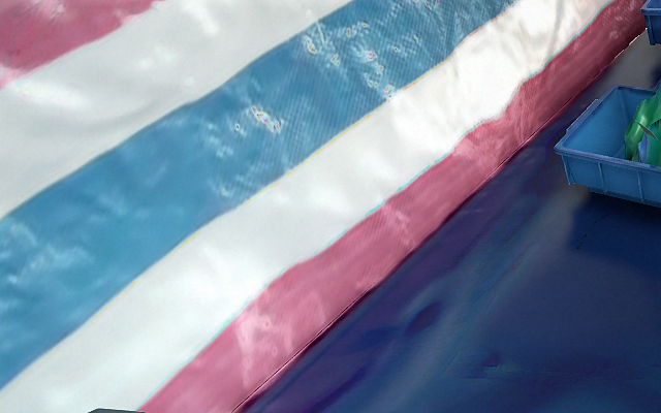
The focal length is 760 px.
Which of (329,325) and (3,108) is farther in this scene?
(329,325)

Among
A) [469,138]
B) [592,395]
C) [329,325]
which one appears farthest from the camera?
[469,138]

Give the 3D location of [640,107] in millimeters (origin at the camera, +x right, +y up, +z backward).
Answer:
(216, 69, -528)

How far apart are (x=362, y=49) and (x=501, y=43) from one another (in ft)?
0.515

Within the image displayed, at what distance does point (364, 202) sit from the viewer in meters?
0.526

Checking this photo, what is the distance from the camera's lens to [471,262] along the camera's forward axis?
533 millimetres

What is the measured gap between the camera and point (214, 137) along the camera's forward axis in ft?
1.484

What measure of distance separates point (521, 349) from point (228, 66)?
245 mm

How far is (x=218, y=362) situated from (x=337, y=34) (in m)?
0.228

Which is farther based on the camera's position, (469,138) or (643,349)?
(469,138)

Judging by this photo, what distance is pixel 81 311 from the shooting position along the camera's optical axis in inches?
16.12

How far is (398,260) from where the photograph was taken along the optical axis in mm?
560

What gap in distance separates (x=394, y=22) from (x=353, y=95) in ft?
0.212

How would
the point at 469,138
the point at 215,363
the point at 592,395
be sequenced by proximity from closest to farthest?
1. the point at 592,395
2. the point at 215,363
3. the point at 469,138

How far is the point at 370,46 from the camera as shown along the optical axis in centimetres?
52.7

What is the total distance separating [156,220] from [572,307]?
262mm

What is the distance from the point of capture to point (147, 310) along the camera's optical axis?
0.435 meters

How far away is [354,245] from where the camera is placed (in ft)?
1.728

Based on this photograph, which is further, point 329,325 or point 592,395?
point 329,325

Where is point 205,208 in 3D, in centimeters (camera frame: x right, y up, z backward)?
(-7.5, -0.1, -45.6)

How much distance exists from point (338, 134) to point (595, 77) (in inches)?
12.00

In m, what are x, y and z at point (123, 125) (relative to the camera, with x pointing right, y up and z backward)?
(-0.113, 0.044, -0.413)

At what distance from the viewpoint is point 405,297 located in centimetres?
52.4
